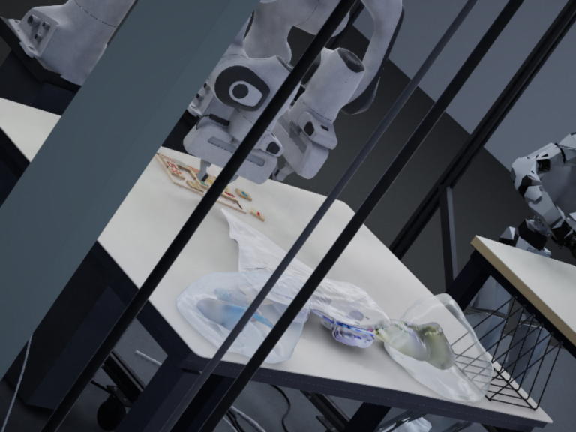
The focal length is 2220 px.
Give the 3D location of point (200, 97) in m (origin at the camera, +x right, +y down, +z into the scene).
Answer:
(-0.193, -0.263, 4.904)

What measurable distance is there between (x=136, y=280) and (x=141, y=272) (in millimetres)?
51

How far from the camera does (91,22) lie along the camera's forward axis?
14.762ft

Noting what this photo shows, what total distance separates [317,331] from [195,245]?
0.937ft

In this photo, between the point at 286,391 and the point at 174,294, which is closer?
the point at 174,294

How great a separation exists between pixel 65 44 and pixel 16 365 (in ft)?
3.062

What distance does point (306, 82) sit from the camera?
4.609m

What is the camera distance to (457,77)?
3.450 m

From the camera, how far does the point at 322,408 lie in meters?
5.896

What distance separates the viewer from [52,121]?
4.347 m

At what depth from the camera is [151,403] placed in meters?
3.816

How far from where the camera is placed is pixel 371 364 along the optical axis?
13.967 ft

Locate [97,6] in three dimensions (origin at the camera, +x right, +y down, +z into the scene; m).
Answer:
(-0.385, -0.425, 4.489)

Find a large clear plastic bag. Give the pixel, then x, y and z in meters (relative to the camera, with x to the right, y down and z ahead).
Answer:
(344, 316), at (0.108, 0.191, 4.224)

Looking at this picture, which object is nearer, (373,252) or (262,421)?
(373,252)

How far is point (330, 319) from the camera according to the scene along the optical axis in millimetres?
4192

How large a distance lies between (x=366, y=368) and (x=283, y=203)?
711mm
